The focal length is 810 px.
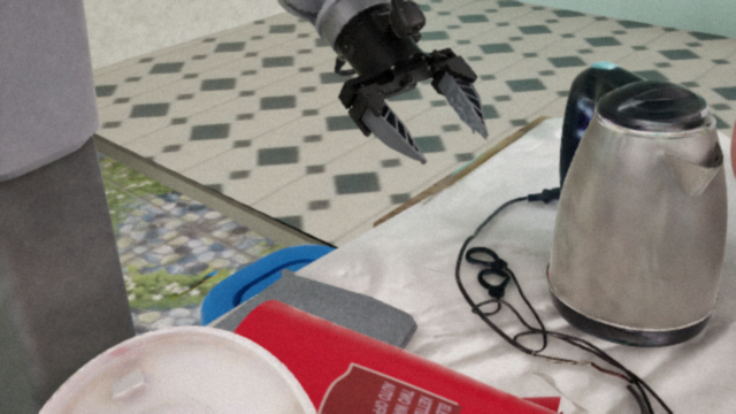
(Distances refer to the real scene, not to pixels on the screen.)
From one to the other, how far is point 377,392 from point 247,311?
328 millimetres

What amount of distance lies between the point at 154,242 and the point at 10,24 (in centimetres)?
169.3

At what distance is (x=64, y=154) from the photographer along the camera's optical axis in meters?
0.674

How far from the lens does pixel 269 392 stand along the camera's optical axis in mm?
378

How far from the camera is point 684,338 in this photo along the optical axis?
767mm

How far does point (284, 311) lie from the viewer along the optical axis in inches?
22.66

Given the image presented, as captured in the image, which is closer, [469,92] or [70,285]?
[70,285]

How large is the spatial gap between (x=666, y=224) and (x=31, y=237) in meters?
0.545

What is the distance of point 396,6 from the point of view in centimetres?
76.5

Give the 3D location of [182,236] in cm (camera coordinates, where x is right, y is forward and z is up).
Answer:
(-52.0, 226.3, -8.2)

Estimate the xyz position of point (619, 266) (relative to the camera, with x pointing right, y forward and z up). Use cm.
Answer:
(22.9, 73.5, -5.4)

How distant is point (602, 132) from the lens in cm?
72.9

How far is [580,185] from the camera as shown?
0.750 m

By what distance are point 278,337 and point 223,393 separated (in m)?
0.160

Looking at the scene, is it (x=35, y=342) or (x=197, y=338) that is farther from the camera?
(x=35, y=342)

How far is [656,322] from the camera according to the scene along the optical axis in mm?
750
